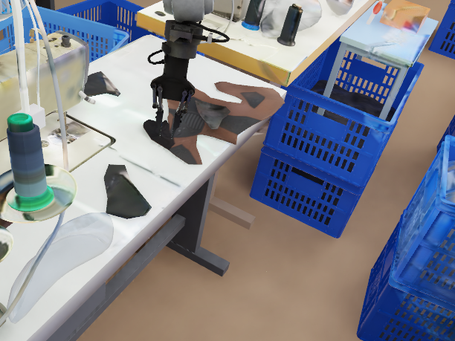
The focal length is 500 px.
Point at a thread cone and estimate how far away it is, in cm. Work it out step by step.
Position in the image: (27, 175)
Opposite edges: (30, 115), (30, 211)
Size in pixels = 211 - 115 = 96 px
Actual size: about 12.5 cm
Distance = focal length * actual size / size in pixels = 500 * 12.5 / 96 = 65.1 cm
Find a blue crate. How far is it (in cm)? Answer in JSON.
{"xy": [422, 244], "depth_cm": 142.6}
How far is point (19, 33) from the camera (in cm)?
77.2
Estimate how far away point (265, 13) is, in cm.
164.0
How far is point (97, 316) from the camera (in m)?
1.460
